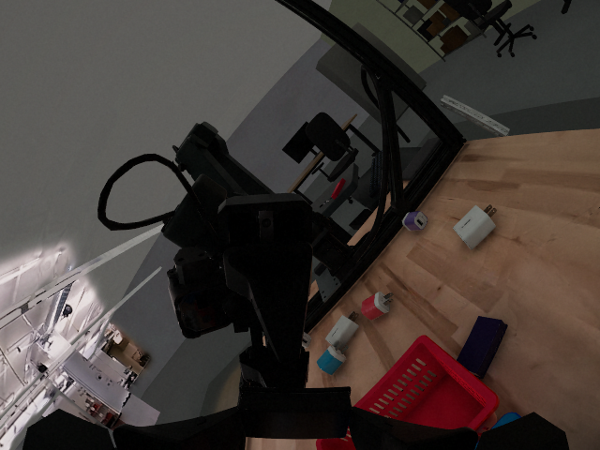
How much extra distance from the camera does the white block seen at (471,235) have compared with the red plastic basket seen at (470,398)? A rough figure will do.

~12 cm

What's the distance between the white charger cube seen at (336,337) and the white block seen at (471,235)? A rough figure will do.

~25 cm

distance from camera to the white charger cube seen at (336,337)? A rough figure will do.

~42 cm

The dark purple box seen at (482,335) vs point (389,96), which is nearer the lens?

The dark purple box seen at (482,335)

